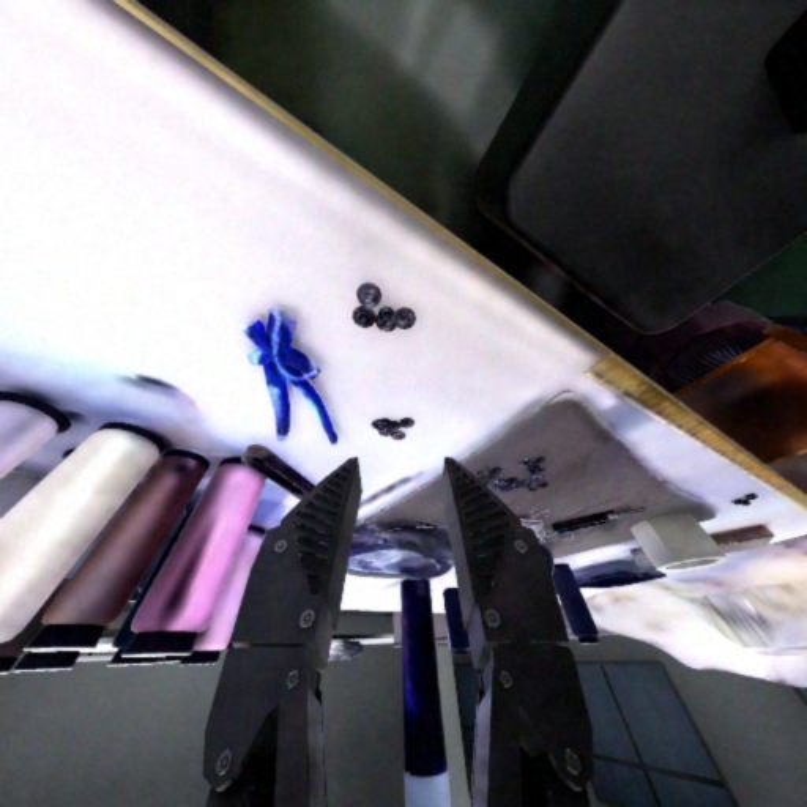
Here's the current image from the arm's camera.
**Looking at this frame, should the TCP go left to align with the shiny blue accessory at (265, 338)? (yes/no)**
yes

**Given the gripper's current pointing direction, how far ahead of the fingertips is the shiny blue accessory?**
0.9 cm

**whats the distance to the white tape roll from the gripper fingers**
35.1 cm

**find the forward offset of the grey brown work mat at (585, 473) from the fingertips along the approach axis**
5.5 cm

